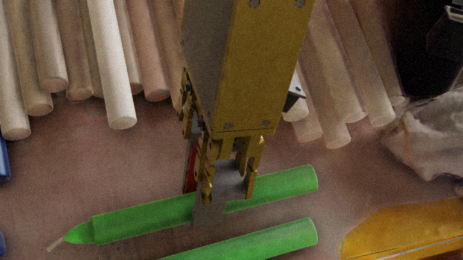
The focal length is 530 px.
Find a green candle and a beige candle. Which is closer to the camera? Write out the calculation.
Green candle: at (172, 209), depth ≈ 40.6 cm
Beige candle: at (49, 33), depth ≈ 47.6 cm
Compare the depths: 40.6 < 47.6
Closer: green candle
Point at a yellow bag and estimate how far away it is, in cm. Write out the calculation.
Pixel: (424, 217)
Opposite edges: (396, 204), (406, 250)
Size in the image = √((406 − 396)² + (250 − 204)²) = 47 px
Physical size ≈ 4.0 cm
Depth = focal length × physical size ÷ size in the image = 530 × 4.0 ÷ 47 = 45.1 cm
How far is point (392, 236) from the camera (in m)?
0.45
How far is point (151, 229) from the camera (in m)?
0.41
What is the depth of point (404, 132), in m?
0.46
